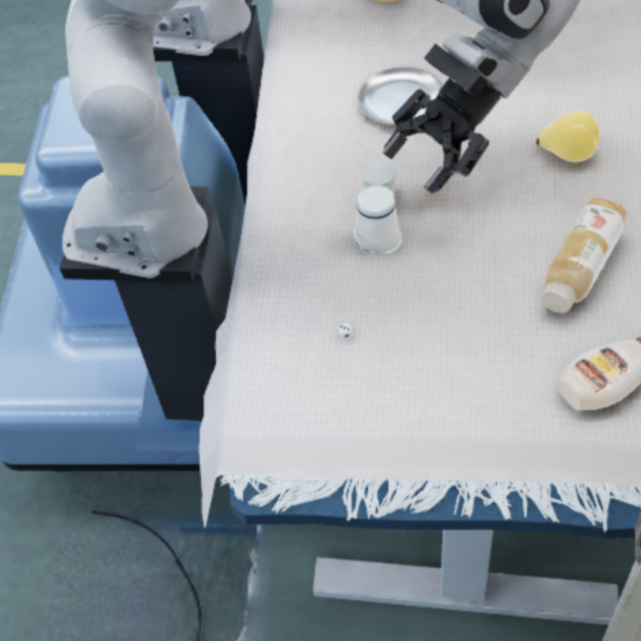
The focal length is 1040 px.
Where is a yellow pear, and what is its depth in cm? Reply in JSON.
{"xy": [564, 132], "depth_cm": 154.2}
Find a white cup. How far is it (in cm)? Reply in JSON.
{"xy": [380, 234], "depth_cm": 150.1}
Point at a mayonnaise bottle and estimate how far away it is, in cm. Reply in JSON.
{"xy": [621, 361], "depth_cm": 131.5}
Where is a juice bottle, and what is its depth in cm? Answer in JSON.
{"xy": [583, 272], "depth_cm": 138.7}
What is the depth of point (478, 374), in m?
1.381
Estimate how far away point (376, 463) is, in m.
1.321
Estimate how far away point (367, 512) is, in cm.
128.3
